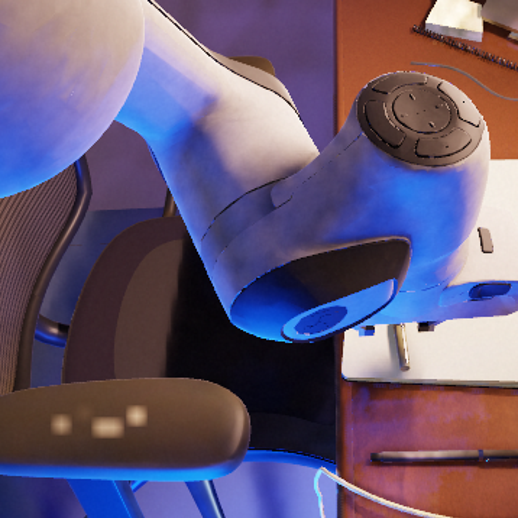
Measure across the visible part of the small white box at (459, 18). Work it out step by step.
True size ~ 7.8 cm
Endpoints: (430, 13), (481, 22)
Size in the image = sqrt((481 - 430)**2 + (22 - 13)**2) = 52 px
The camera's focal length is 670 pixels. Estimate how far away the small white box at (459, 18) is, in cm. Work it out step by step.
Depth = focal length * true size / size in the image = 670 * 7.8 / 52 = 100.5 cm
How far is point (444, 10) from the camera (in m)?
1.006
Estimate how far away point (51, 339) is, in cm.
109.7
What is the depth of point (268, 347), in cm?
101.4
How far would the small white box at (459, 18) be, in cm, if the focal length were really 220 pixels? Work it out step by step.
Depth = focal length * true size / size in the image = 220 * 7.8 / 52 = 33.0 cm
